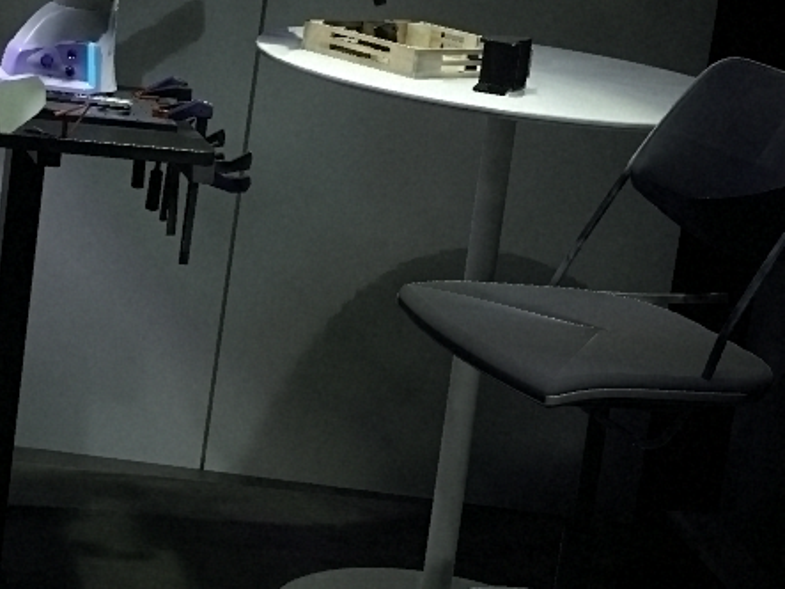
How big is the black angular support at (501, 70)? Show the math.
Actual span: about 10.3 cm
Edge pixels: (498, 95), (507, 35)
Span in pixels = sqrt((507 - 498)^2 + (95 - 35)^2) = 61 px
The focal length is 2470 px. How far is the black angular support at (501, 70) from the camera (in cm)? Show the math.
Depth = focal length * actual span / span in pixels = 2470 * 10.3 / 61 = 417.1 cm
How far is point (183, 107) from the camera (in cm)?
421.5
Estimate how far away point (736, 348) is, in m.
3.795
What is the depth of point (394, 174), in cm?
525.2
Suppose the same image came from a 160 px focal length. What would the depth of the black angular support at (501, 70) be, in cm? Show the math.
Depth = focal length * actual span / span in pixels = 160 * 10.3 / 61 = 27.0 cm
